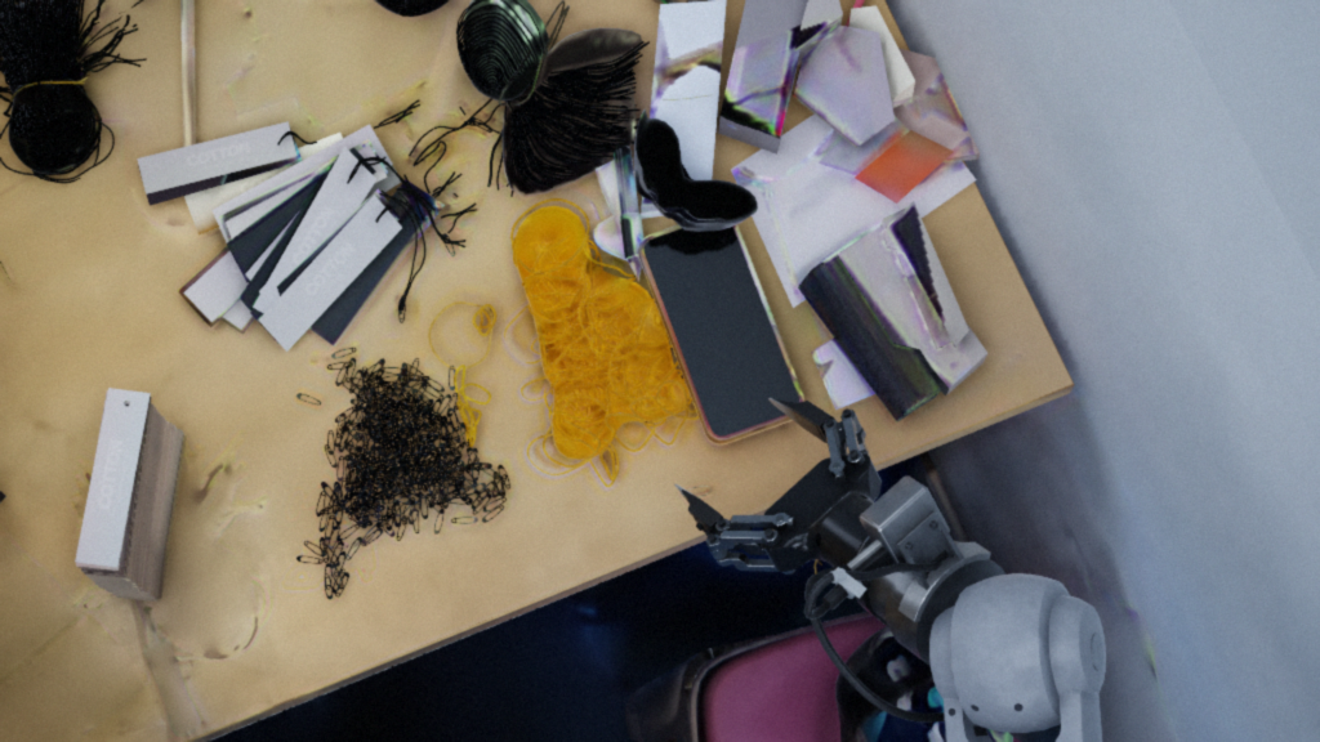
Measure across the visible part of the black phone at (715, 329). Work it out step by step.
Physical size ≈ 7.9 cm
Endpoints: (671, 346), (769, 309)
Size in the image = √((769 - 671)² + (346 - 309)²) = 105 px
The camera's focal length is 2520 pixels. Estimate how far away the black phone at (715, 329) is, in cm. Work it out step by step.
Depth = focal length × physical size / size in the image = 2520 × 7.9 / 105 = 189.6 cm
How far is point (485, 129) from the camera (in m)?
1.95
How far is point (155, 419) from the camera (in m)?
1.80
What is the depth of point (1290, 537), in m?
1.61
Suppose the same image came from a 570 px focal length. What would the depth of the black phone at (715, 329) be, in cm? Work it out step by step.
Depth = focal length × physical size / size in the image = 570 × 7.9 / 105 = 42.9 cm
